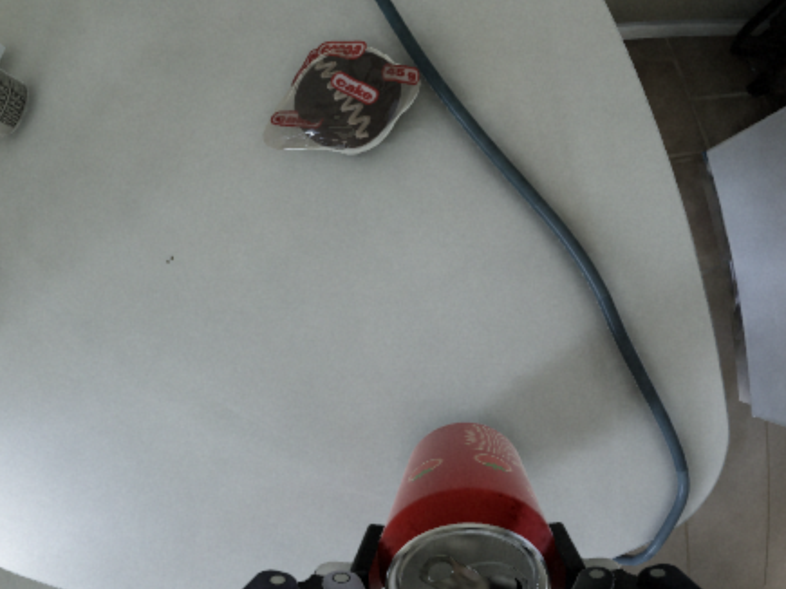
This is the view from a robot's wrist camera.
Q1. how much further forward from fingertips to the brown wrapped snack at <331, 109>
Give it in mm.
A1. 54 mm

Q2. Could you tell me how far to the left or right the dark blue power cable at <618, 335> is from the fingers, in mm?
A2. 91 mm to the right

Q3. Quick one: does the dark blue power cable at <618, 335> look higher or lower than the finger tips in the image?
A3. higher

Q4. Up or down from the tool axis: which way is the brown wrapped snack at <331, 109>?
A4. up

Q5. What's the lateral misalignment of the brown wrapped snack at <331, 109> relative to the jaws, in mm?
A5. 73 mm to the left

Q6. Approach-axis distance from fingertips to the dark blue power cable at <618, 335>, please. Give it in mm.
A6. 82 mm

